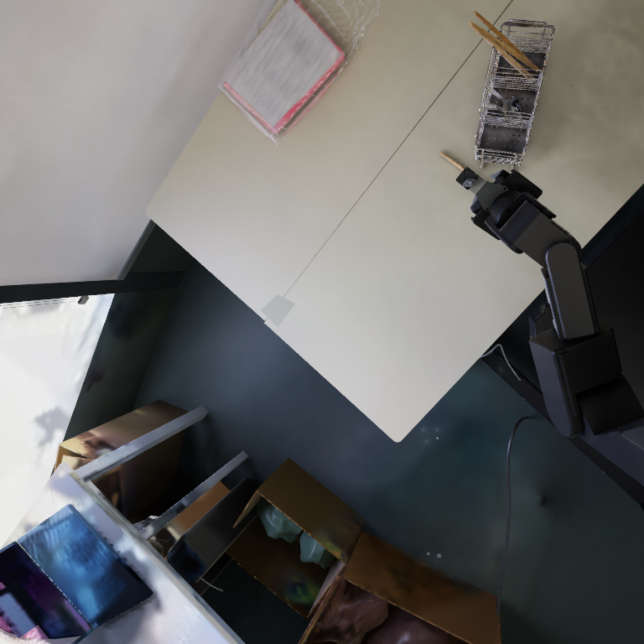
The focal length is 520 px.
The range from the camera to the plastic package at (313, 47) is 106 centimeters.
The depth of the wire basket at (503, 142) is 98 centimeters.
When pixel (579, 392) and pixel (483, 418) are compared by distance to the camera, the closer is pixel (579, 392).
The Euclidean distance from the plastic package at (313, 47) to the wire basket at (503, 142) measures 43 centimeters.
